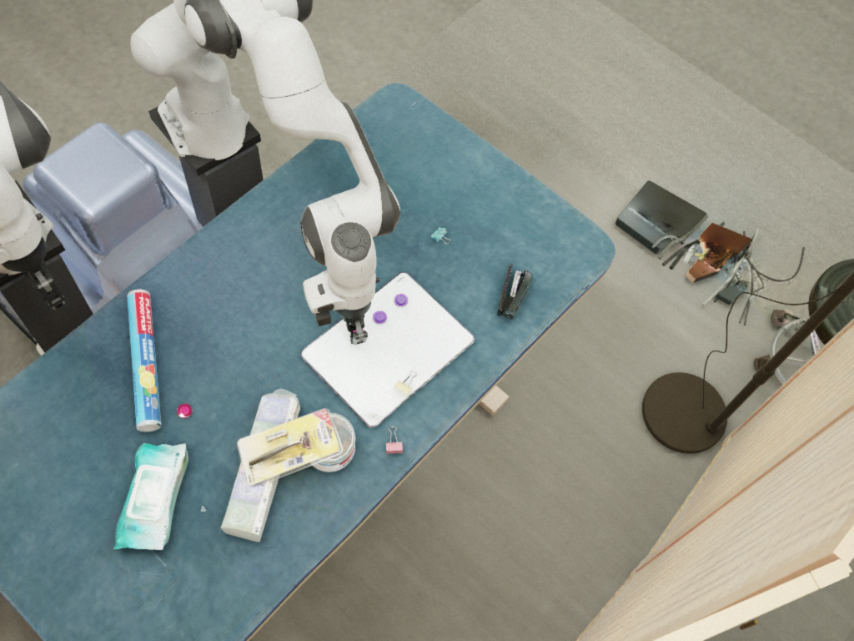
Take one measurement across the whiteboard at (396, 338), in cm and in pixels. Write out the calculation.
Actual size ≈ 29.7 cm
Edge pixels: (334, 392), (438, 302)
Size in pixels = sqrt((438 - 334)^2 + (392 - 302)^2) = 138 px
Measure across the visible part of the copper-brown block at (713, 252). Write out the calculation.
Actual size ≈ 11.9 cm
Edge pixels: (698, 237), (724, 263)
Size in pixels = sqrt((724 - 698)^2 + (263 - 237)^2) = 37 px
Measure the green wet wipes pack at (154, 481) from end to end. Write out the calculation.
Actual size ≈ 19.9 cm
Edge pixels: (138, 549), (164, 444)
Size in pixels = sqrt((164 - 138)^2 + (549 - 444)^2) = 108 px
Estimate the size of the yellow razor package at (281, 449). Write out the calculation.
Actual size ≈ 18.8 cm
Edge pixels: (242, 464), (336, 430)
Size in pixels = sqrt((336 - 242)^2 + (464 - 430)^2) = 100 px
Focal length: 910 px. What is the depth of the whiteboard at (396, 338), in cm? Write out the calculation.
Distance from the camera = focal length * actual size / size in pixels = 910 * 29.7 / 138 = 195.8 cm
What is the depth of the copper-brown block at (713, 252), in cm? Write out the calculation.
Distance from the camera = focal length * actual size / size in pixels = 910 * 11.9 / 37 = 292.7 cm
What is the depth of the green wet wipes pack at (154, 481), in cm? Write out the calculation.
Distance from the camera = focal length * actual size / size in pixels = 910 * 19.9 / 108 = 167.7 cm
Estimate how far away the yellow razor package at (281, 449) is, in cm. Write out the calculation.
Distance from the camera = focal length * actual size / size in pixels = 910 * 18.8 / 100 = 171.1 cm
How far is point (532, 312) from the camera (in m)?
1.963
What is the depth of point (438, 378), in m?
1.879
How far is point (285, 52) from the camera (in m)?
1.453
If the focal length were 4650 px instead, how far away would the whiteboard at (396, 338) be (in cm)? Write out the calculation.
Distance from the camera = focal length * actual size / size in pixels = 4650 * 29.7 / 138 = 1000.8 cm
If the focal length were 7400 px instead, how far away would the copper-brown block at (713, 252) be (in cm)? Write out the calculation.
Distance from the camera = focal length * actual size / size in pixels = 7400 * 11.9 / 37 = 2380.0 cm
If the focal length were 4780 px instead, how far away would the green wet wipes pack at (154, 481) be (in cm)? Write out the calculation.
Distance from the camera = focal length * actual size / size in pixels = 4780 * 19.9 / 108 = 880.8 cm
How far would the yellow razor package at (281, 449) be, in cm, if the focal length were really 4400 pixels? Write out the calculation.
Distance from the camera = focal length * actual size / size in pixels = 4400 * 18.8 / 100 = 827.2 cm
